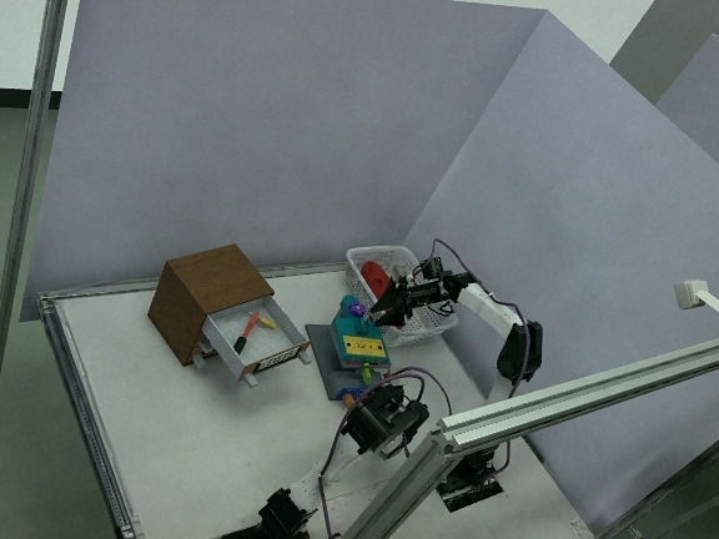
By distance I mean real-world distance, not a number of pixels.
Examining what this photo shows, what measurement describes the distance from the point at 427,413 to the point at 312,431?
0.320 metres

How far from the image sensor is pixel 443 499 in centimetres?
191.1

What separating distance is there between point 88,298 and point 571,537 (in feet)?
4.620

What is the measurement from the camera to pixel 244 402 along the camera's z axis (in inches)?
73.11

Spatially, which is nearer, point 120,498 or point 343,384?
point 120,498

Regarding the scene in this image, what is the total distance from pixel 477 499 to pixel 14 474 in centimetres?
140.1

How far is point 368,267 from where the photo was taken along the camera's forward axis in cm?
232.3

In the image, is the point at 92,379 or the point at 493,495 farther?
the point at 493,495

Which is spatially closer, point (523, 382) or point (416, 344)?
point (523, 382)

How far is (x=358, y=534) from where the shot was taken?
79.7 cm

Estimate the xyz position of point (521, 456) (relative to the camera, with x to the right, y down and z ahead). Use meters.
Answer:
(0.457, 0.529, 2.129)

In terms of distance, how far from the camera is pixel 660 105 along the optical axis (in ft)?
8.902

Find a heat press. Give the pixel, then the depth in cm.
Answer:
(321, 339), 211.3 cm

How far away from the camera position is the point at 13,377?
2484 mm

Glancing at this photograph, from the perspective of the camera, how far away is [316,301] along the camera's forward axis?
2.235 m

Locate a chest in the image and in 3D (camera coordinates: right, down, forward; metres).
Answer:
(220,312), at (-0.337, 0.104, 1.794)

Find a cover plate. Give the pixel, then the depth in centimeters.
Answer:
(365, 349), 196.9 centimeters

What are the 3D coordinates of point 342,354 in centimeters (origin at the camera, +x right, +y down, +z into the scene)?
(-4.4, 22.2, 193.6)

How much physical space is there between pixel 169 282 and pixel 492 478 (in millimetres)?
1009

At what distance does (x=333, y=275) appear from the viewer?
7.730 ft
